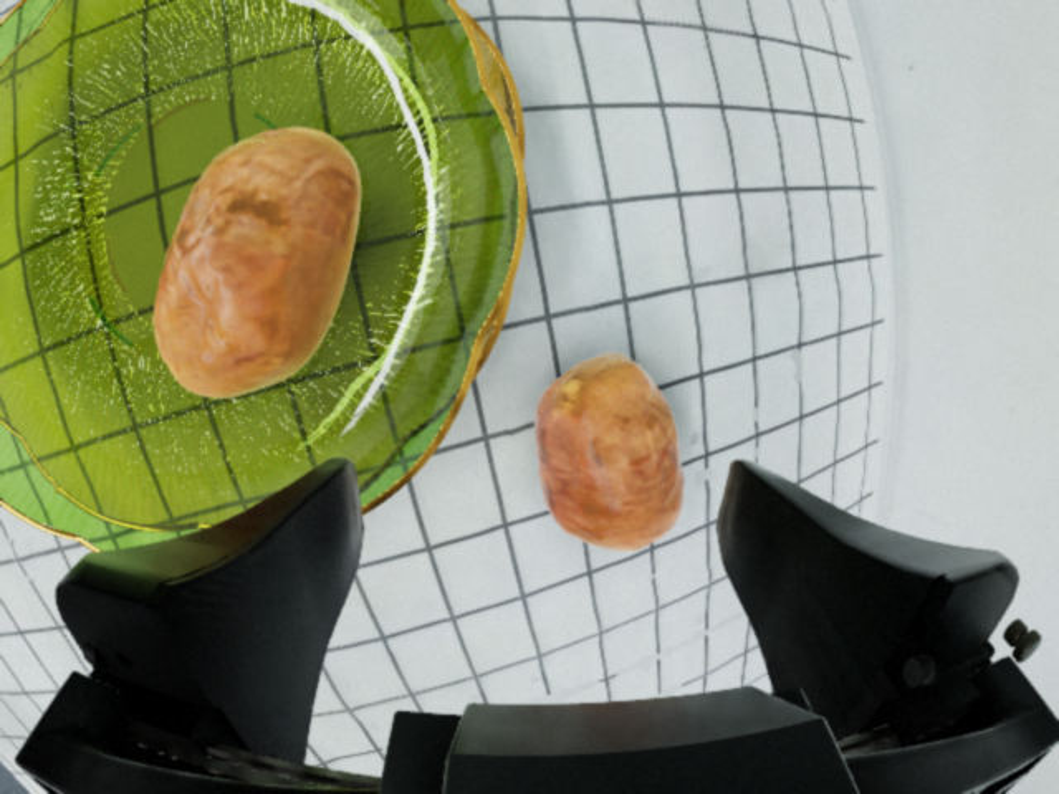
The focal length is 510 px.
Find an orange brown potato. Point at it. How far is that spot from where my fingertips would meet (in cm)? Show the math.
Where the fingertips would meet: at (543, 490), depth: about 11.7 cm
Orange brown potato: at (589, 470), depth: about 18.9 cm
Forward = object depth - fingertip depth = 18.9 - 11.7 = 7.2 cm
Right of the fingertips: about 2.0 cm
Down from the fingertips: about 0.6 cm
Total distance = sqrt(forward^2 + right^2 + down^2) = sqrt(7.2^2 + 2.0^2 + 0.6^2) = 7.5 cm
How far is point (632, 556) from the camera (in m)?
0.273
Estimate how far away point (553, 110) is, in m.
0.201
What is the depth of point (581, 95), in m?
0.203
